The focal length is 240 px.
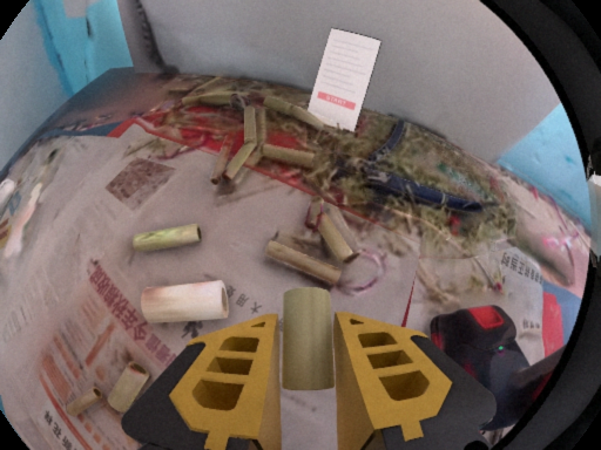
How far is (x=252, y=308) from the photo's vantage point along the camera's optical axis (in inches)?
7.42

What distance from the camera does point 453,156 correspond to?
0.309m

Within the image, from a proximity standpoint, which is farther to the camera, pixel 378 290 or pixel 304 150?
pixel 304 150

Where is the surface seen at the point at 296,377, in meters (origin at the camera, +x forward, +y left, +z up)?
(0.069, 0.001, -0.051)

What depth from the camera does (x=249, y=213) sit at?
0.773ft

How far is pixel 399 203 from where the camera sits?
0.836ft

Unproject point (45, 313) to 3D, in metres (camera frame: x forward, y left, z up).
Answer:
(0.150, 0.287, -0.100)

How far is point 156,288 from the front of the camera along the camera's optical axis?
16.3 centimetres

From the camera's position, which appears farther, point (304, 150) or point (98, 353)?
point (304, 150)

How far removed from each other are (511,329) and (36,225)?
1.875ft

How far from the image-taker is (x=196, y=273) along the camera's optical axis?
0.200 meters

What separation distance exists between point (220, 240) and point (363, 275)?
5.33 inches

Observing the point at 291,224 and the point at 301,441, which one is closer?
the point at 301,441

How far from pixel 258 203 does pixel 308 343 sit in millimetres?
184

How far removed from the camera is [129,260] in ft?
0.650

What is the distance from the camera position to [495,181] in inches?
11.92

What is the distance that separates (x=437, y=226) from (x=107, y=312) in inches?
13.98
